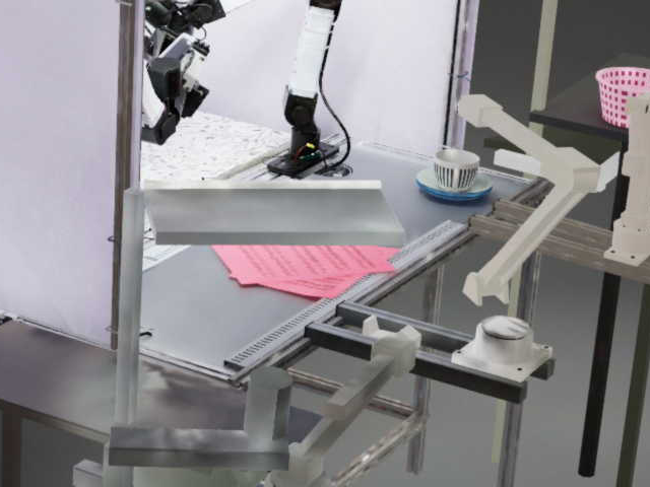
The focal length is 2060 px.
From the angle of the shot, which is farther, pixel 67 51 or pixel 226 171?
pixel 226 171

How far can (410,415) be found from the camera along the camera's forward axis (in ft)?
15.162

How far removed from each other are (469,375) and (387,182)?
3.209 ft

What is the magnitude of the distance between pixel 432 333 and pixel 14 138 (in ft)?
2.520

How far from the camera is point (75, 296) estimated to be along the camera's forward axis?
341.7 cm

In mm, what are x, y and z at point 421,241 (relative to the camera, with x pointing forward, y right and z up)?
(3928, 185, 3)

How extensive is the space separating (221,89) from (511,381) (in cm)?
155.3

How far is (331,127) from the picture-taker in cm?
453.5

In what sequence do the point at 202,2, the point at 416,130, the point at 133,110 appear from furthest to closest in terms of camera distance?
the point at 416,130 → the point at 202,2 → the point at 133,110

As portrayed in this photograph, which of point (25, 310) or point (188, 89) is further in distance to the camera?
point (188, 89)

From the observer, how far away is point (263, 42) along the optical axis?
456.2cm

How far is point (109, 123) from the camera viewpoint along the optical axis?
3271 millimetres

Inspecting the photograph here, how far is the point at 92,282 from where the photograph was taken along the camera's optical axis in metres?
3.388

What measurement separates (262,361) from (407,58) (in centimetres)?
120.1

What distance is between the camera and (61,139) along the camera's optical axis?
333.2cm

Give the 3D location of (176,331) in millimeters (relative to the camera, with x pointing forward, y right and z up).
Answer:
(3481, -251, -148)

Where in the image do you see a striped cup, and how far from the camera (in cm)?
(448, 162), 414.4 cm

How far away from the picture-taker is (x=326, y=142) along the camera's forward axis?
14.435ft
